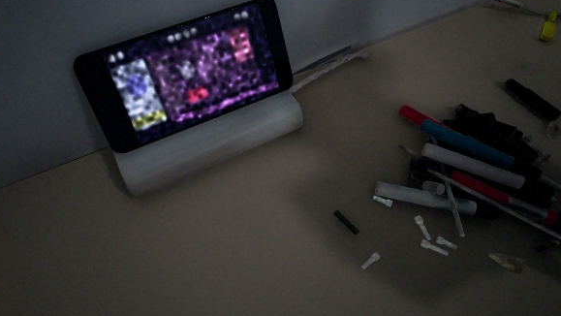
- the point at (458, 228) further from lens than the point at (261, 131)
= No.
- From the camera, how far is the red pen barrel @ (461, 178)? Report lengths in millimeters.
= 270
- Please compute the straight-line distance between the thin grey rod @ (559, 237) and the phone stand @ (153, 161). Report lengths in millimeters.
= 279
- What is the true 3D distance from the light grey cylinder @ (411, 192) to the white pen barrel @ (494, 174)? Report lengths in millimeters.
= 58
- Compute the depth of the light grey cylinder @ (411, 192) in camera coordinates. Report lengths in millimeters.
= 268
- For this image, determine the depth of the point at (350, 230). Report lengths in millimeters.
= 264
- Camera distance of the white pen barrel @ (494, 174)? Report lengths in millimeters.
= 271
